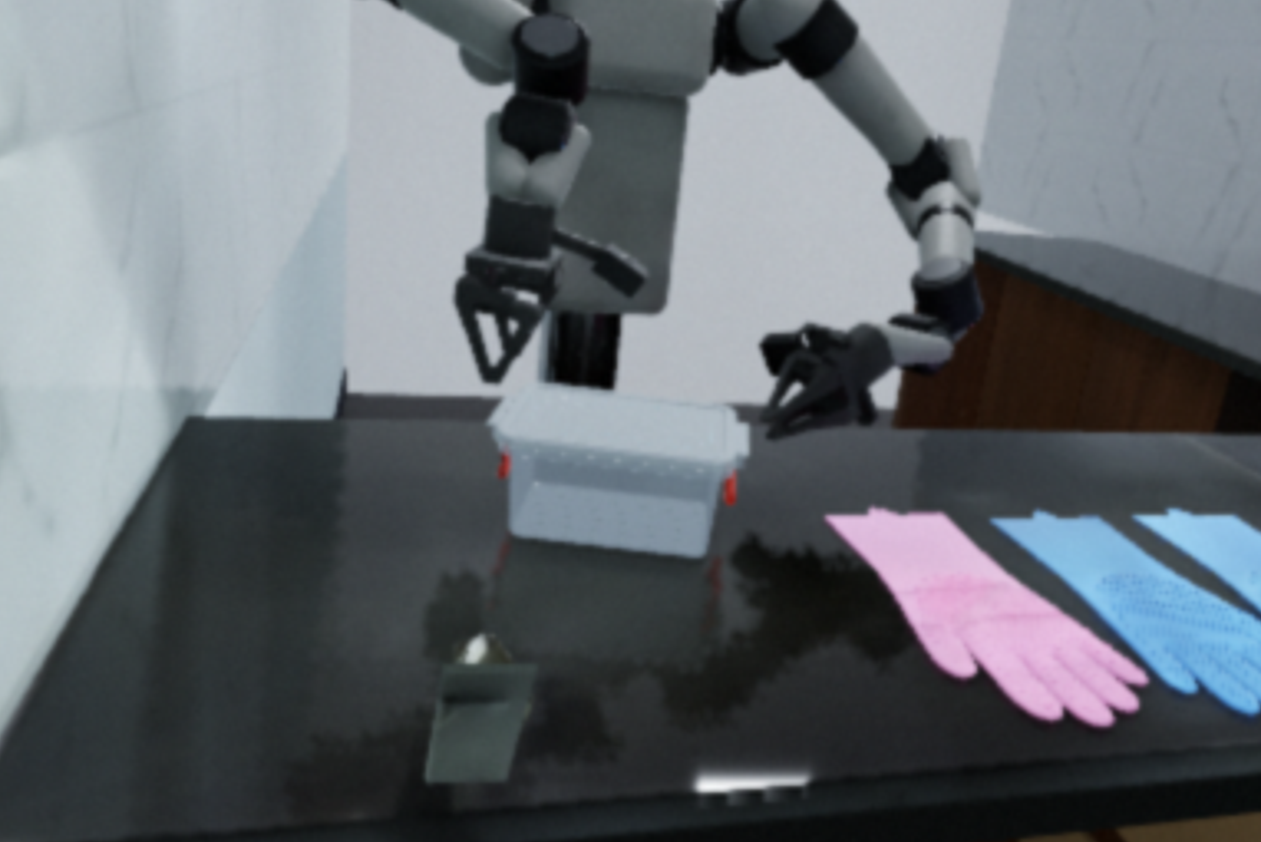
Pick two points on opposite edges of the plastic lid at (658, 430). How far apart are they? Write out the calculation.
True size: about 21.9 cm
Edge pixels: (495, 410), (749, 442)
Apparent size = sqrt((749 - 495)^2 + (442 - 410)^2) = 256 px
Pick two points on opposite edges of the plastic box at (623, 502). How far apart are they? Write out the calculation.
True size: about 17.0 cm
Edge pixels: (508, 498), (715, 506)
Apparent size = sqrt((715 - 508)^2 + (506 - 498)^2) = 207 px
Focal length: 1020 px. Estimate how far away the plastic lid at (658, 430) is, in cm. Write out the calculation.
Distance = focal length * true size / apparent size = 1020 * 21.9 / 256 = 87.3 cm
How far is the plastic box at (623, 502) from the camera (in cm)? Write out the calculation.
Distance = focal length * true size / apparent size = 1020 * 17.0 / 207 = 83.8 cm
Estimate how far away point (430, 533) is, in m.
0.843
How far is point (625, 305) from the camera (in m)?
1.305
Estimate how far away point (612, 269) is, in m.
0.832
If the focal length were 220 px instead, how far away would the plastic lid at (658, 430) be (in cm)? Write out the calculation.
Distance = focal length * true size / apparent size = 220 * 21.9 / 256 = 18.8 cm
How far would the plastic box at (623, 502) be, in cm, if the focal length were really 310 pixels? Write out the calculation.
Distance = focal length * true size / apparent size = 310 * 17.0 / 207 = 25.5 cm
